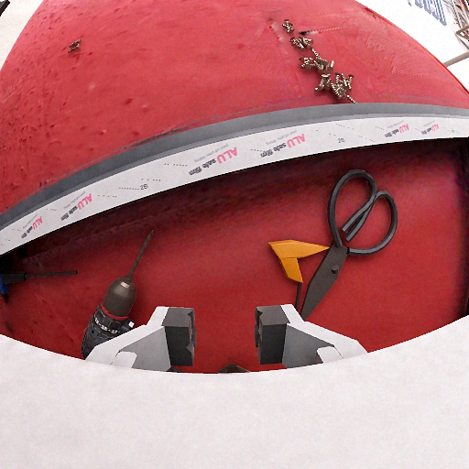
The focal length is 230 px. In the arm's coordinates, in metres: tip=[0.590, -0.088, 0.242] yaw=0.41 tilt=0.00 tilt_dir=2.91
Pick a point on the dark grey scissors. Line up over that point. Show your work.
Dark grey scissors: pixel (327, 266)
Going straight down, the gripper lands at: (222, 240)
Gap right in the picture ≈ 0.131 m
Gap up in the picture ≈ -0.032 m
Picture right, in the arm's axes = (cos(yaw), sin(yaw)) = (cos(0.41), sin(0.41)) = (0.917, 0.399)
Picture up, in the arm's axes = (-sin(yaw), cos(yaw)) = (-0.399, 0.917)
Move = gap right × picture right + gap up × picture up = 0.131 × (0.917, 0.399) + (-0.032) × (-0.399, 0.917) = (0.133, 0.023) m
Goal = tip + move = (0.590, -0.088) + (0.133, 0.023) = (0.723, -0.065) m
Distance to move = √(0.133² + 0.023²) = 0.135 m
Already lined up (within 0.02 m)? 0.135 ≥ 0.02, so no
